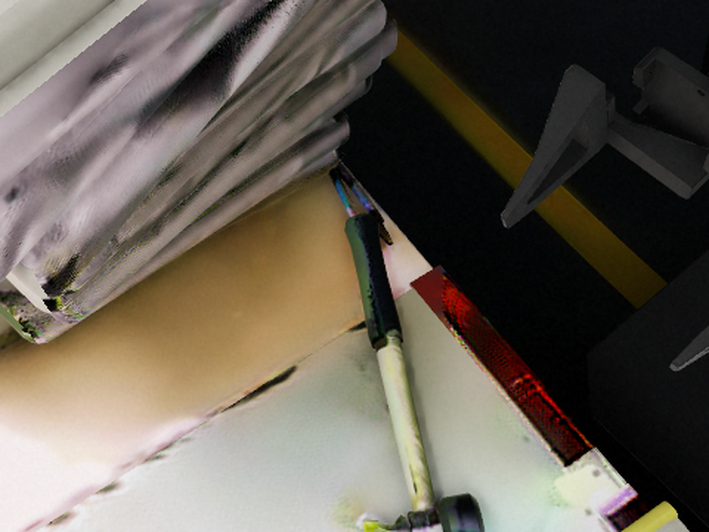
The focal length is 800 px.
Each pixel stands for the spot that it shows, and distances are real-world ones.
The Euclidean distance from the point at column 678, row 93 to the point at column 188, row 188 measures 30.9 cm.
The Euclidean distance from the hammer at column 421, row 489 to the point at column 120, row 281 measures 24.7 cm.
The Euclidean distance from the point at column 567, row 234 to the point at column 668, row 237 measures 17.6 cm.
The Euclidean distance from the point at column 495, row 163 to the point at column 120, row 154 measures 122.0 cm.
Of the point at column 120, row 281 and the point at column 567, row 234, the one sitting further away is the point at column 567, row 234.
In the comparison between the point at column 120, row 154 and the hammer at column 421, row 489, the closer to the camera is the point at column 120, row 154.
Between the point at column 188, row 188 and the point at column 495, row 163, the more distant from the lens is the point at column 495, row 163.
